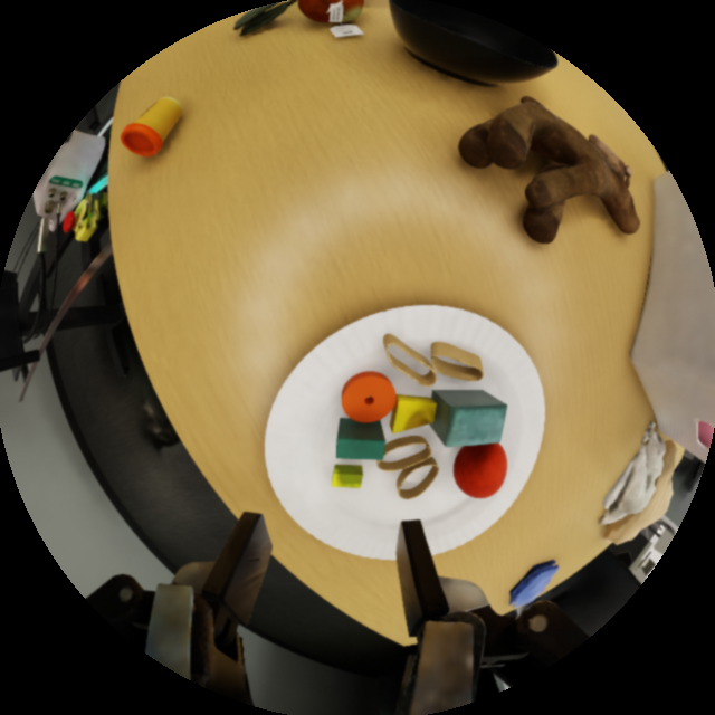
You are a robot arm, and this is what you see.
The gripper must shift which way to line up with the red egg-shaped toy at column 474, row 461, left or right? Right
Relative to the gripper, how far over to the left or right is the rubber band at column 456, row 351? 0.073 meters to the right
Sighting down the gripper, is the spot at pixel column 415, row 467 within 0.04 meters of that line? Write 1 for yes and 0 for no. 0
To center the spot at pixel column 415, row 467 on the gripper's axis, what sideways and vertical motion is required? 0.052 meters to the right, 0.034 meters down
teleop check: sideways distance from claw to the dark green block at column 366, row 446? 0.015 meters to the right
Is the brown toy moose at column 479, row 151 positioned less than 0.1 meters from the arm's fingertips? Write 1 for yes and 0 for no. 0
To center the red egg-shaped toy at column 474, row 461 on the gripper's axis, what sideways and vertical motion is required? 0.087 meters to the right, 0.017 meters down
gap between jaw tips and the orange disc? 0.092 meters
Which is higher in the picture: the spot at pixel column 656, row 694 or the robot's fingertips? The robot's fingertips
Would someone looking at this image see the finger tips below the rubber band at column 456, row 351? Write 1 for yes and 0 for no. 1
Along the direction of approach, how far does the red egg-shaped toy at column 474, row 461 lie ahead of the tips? 0.067 meters
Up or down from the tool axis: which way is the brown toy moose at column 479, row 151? Up
